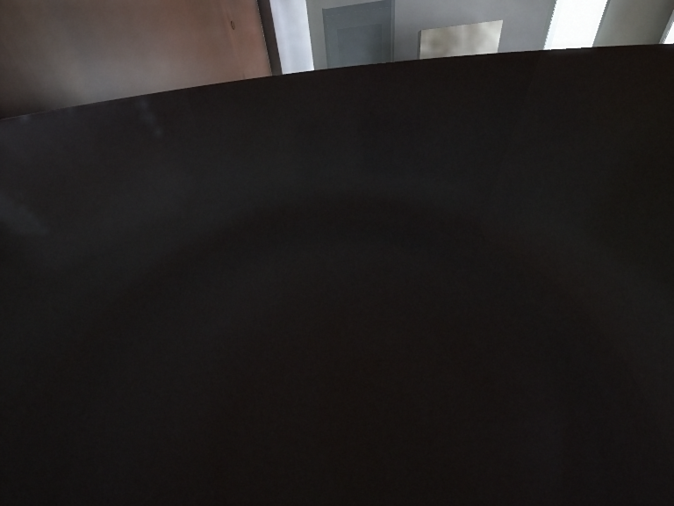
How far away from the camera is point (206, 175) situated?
4.76 inches

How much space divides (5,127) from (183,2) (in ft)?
0.377

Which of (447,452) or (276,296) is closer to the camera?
(447,452)

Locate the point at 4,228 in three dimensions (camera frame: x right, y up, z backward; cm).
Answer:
(-8.7, 0.6, -7.6)

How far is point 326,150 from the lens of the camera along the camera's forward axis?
0.433 ft

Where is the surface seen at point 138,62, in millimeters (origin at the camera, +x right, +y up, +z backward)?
(-83, 79, -121)

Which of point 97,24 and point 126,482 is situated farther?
point 97,24

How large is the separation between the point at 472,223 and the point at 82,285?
13.9 centimetres

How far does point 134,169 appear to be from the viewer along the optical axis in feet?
0.340

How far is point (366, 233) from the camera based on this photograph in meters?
0.135

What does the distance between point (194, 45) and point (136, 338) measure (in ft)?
0.491

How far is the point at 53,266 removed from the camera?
8.5cm

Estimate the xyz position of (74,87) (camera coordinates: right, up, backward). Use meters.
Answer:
(-0.089, 0.056, -0.097)

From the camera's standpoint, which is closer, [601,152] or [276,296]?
[601,152]

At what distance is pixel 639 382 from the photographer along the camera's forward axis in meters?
0.062

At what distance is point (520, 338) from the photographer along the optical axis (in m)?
0.083

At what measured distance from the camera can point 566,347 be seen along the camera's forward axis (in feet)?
0.253

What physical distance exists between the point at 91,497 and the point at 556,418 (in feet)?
0.335

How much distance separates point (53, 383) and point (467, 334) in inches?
4.51

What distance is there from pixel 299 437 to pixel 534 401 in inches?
2.21

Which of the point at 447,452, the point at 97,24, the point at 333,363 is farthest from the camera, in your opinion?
the point at 97,24

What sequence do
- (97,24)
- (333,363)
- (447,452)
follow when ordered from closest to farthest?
(447,452) < (333,363) < (97,24)

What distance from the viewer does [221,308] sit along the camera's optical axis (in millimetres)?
104
